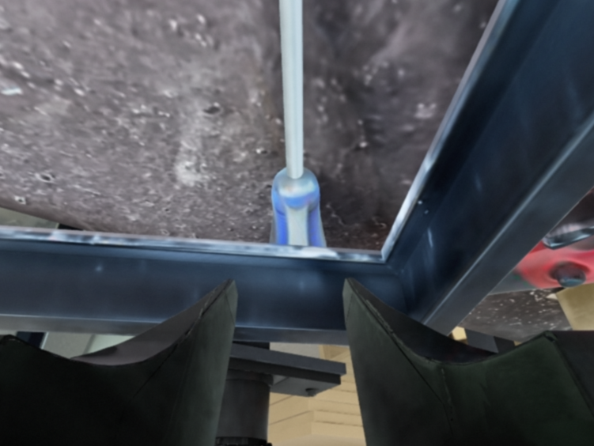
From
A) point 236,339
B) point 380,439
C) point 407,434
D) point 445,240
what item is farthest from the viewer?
point 236,339

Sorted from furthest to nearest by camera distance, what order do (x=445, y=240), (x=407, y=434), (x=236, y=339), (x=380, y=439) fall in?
(x=236, y=339), (x=445, y=240), (x=380, y=439), (x=407, y=434)

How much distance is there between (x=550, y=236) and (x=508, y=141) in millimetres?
88

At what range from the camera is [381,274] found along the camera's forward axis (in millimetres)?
187

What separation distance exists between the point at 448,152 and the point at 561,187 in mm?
38

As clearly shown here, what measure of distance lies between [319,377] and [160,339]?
355 mm

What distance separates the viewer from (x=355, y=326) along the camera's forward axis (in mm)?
125

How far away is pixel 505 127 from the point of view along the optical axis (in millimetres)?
111

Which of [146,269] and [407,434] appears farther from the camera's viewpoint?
[146,269]

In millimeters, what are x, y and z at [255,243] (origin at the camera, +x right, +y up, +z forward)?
(-20, -10, 176)

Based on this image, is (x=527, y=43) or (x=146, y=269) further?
(x=146, y=269)

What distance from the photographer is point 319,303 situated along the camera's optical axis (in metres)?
0.17

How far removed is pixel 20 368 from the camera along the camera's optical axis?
0.123 ft

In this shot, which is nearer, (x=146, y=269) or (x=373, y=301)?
(x=373, y=301)

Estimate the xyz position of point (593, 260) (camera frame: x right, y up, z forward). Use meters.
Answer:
(0.140, -0.018, 0.173)

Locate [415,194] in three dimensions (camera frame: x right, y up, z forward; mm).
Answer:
(47, 11, 145)

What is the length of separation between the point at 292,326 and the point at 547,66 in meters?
0.13

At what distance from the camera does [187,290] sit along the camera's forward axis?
0.17m

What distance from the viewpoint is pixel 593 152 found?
3.57 inches

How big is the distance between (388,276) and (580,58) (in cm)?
12.3

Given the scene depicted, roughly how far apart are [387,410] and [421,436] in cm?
2.3

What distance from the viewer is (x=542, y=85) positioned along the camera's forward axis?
0.10 meters

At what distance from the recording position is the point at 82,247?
0.17 meters
